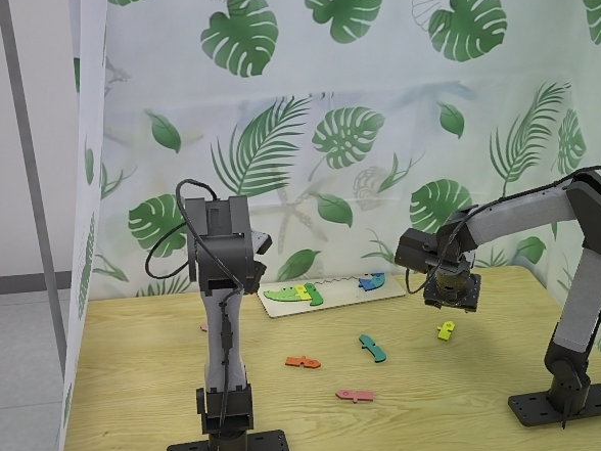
<question>Find the distance between the wooden crocodile puzzle board at [347, 288] and the camera.</question>
<answer>Around 5.4 feet.</answer>
<question>Can you tell how far the spot at [437, 379] is from the camera?</question>
<answer>Around 4.5 feet.</answer>
<question>Out of the spot at [317, 341] and the spot at [465, 450], which one is the farther away?</question>
<answer>The spot at [317, 341].</answer>
<question>Which is more close to camera, the spot at [391, 294] or the spot at [177, 408]?</question>
<answer>The spot at [177, 408].</answer>
<question>Tell me the distance from the viewpoint to the spot at [530, 303].</question>
<answer>Around 5.3 feet.</answer>
<question>How much distance separates the camera from the spot at [279, 408]?</question>
<answer>Around 4.2 feet.</answer>
